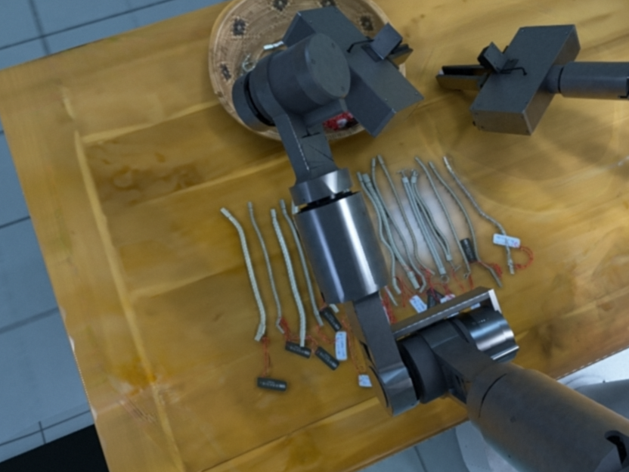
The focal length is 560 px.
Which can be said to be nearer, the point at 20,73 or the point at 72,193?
the point at 72,193

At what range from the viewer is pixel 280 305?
77.7 centimetres

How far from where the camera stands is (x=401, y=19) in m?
0.93

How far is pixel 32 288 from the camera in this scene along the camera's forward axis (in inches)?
61.88

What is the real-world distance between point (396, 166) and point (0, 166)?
1331mm

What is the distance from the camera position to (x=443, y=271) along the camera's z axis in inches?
31.06

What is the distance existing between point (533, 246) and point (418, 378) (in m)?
0.36

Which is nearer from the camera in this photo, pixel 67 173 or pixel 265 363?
pixel 265 363

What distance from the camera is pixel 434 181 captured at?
840 millimetres

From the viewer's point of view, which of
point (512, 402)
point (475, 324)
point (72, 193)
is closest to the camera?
point (512, 402)

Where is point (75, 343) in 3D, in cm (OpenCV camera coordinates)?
(-31.6, 14.3, 76.4)

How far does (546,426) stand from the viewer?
1.176ft

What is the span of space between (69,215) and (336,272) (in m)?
0.48

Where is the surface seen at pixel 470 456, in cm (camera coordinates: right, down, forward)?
(37.2, 52.4, 129.4)

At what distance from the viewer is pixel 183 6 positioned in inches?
73.63

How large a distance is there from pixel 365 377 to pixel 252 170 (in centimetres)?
34.3

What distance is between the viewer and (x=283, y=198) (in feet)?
2.73
